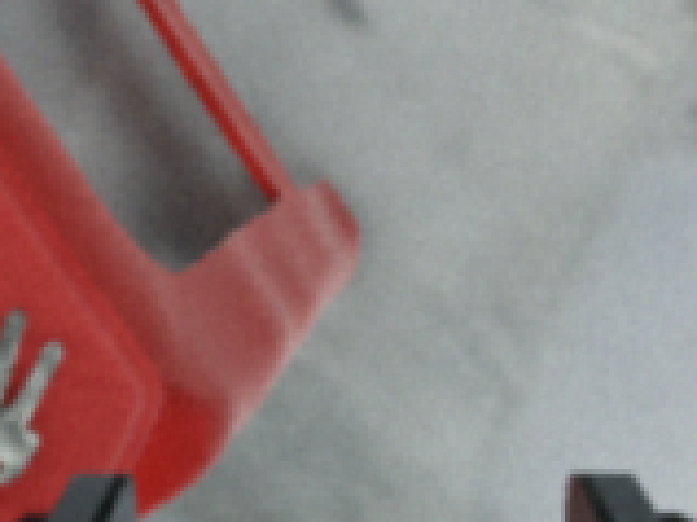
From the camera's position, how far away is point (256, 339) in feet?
1.626

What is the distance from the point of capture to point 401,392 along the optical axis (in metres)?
0.835

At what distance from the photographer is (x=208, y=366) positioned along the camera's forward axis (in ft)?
1.389

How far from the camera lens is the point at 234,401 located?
1.417 ft

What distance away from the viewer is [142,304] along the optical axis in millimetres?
394

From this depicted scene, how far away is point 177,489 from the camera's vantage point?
0.405 metres

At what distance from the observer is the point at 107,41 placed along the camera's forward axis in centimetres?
79.2

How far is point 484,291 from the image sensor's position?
82.3 cm
